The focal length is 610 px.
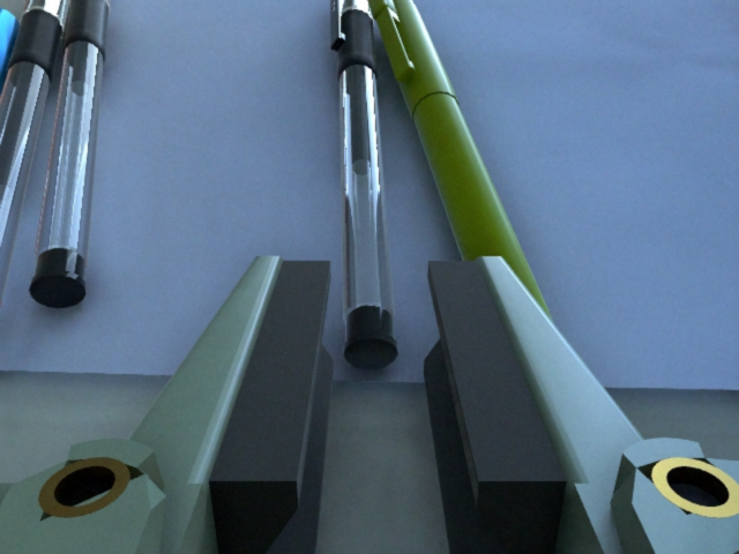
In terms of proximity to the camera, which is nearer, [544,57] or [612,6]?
[544,57]

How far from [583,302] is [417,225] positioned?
0.127 ft

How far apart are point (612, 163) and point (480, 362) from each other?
3.97 inches

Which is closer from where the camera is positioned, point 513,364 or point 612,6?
point 513,364

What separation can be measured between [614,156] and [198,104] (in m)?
0.11

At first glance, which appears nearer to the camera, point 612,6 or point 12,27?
point 12,27

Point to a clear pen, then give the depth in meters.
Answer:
(79, 103), 0.150 meters

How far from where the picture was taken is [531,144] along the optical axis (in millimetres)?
155

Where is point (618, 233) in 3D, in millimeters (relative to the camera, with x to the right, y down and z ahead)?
(54, -9, 134)

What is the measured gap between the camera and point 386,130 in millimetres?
159

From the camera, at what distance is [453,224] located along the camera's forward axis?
0.419 feet

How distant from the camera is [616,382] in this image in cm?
11.0

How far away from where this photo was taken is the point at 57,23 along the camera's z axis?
183mm

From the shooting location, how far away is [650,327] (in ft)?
0.39

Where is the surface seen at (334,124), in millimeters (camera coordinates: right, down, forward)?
(-9, -40, 161)

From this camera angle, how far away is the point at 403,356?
0.11 meters

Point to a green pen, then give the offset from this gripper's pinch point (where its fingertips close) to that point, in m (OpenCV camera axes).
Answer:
[443, 126], offset (0.016, -0.043, 0.042)

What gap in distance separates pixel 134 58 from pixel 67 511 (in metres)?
0.17

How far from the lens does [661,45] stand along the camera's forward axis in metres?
0.19
